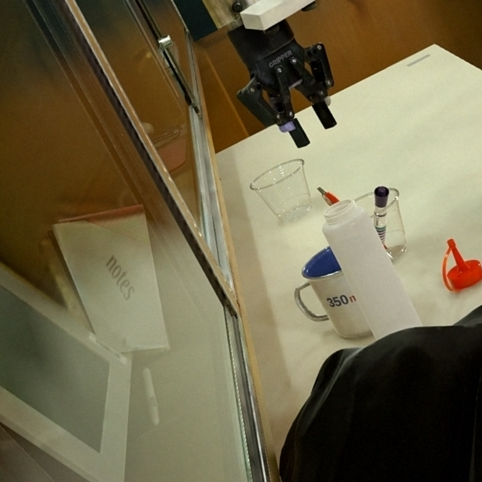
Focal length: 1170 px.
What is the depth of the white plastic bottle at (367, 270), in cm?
126.8
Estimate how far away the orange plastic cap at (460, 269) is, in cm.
133.4
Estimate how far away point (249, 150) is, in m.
2.42
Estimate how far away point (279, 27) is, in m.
1.45
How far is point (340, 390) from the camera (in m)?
0.93
